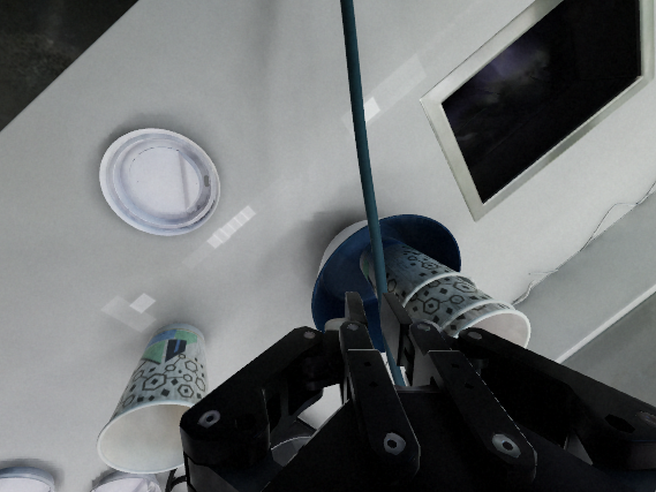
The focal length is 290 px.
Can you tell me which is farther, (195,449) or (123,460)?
(123,460)

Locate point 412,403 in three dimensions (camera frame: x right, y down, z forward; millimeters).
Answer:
(24, 46, 87)

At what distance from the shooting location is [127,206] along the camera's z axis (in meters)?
0.252

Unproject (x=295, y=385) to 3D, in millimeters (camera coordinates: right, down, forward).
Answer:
(-14, 57, 120)

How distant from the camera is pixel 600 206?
0.471m

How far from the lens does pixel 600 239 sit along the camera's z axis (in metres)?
0.497

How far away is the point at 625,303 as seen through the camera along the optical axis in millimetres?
423

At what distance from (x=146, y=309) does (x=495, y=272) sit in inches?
18.81

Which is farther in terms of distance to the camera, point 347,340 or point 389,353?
point 389,353

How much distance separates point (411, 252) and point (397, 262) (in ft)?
0.070

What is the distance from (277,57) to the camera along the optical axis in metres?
0.249

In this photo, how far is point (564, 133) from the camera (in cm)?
39.4

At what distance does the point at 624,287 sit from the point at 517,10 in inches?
15.75

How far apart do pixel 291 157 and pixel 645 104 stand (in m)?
0.488

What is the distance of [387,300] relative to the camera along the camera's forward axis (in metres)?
0.155

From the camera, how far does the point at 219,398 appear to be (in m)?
0.083

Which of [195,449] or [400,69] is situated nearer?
[195,449]
